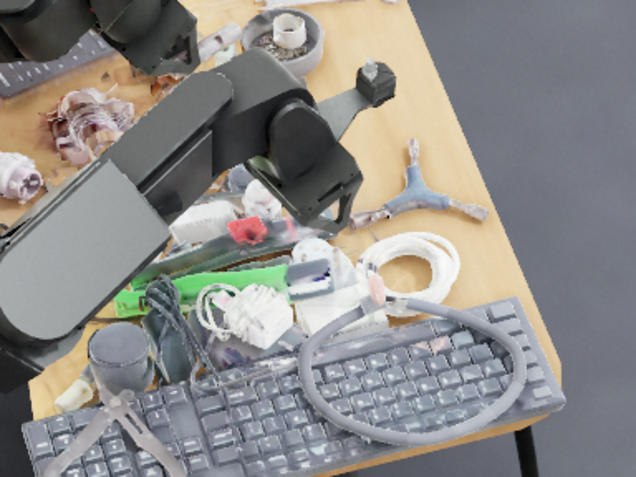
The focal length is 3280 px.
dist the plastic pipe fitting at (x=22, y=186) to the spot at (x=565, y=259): 0.56 meters
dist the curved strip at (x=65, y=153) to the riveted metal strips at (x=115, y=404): 0.32 meters
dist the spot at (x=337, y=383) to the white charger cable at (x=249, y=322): 0.09 meters
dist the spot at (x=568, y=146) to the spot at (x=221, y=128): 0.75 meters
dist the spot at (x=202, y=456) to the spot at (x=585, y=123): 0.77 meters
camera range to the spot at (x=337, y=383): 2.74 meters
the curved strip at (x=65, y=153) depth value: 2.96 meters
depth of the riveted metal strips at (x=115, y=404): 2.72 meters
